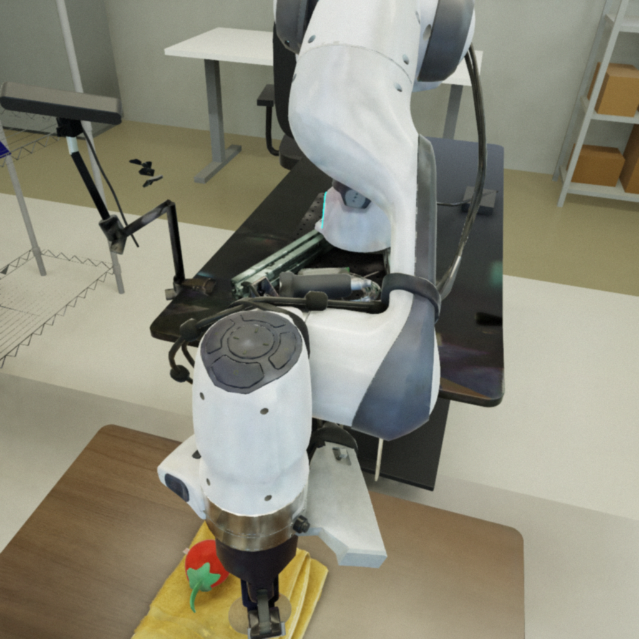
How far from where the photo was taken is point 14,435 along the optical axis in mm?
1741

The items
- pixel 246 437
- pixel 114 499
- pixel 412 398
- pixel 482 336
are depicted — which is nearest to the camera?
pixel 246 437

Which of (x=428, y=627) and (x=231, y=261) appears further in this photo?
(x=231, y=261)

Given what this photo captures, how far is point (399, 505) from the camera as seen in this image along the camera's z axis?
76.7 centimetres

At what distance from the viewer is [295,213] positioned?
133.8 centimetres

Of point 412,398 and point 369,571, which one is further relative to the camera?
point 369,571

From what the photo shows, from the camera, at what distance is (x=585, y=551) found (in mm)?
1490

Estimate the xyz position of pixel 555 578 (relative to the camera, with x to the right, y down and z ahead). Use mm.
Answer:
(606, 667, 1427)

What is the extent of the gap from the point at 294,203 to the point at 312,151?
0.91 metres

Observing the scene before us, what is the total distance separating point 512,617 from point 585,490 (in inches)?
45.55

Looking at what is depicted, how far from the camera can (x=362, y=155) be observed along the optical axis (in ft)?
1.52

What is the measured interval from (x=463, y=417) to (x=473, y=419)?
3.5 cm

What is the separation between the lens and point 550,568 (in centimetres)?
144.9

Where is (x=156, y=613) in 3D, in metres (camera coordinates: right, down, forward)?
(-0.183, 0.330, 0.624)

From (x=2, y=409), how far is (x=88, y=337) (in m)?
0.41

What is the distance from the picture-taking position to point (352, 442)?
54.0cm

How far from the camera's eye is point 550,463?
1725 millimetres
